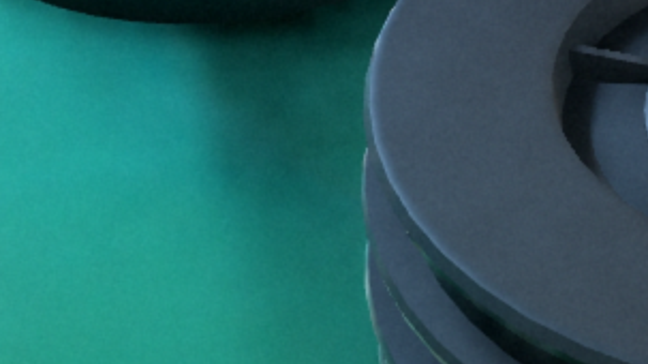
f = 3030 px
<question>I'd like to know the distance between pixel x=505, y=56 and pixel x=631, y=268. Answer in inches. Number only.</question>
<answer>1.6</answer>
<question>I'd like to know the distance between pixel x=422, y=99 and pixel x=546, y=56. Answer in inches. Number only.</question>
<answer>0.7</answer>
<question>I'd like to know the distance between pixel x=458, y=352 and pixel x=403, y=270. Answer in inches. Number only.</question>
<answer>0.6</answer>
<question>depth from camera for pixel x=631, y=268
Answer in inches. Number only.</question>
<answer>13.2</answer>
